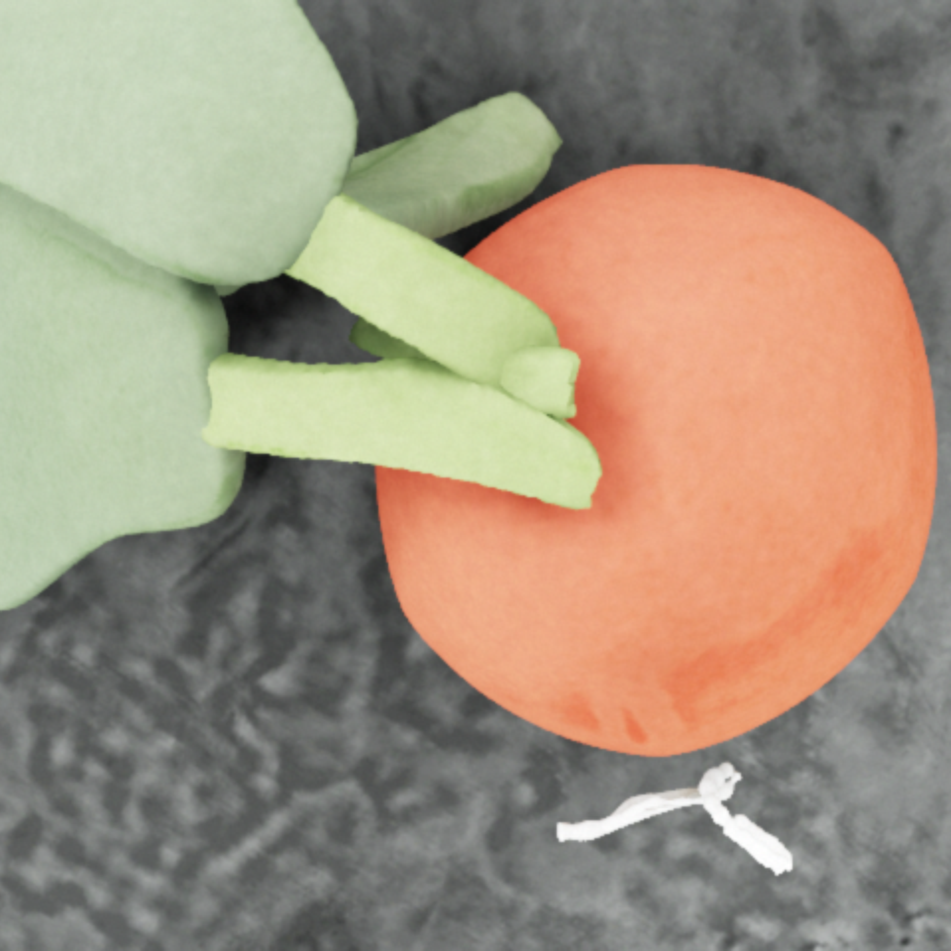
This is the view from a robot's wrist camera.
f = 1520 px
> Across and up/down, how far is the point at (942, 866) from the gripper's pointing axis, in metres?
0.093 metres to the right; 0.083 metres down
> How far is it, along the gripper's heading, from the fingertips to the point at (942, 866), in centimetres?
12.7 centimetres
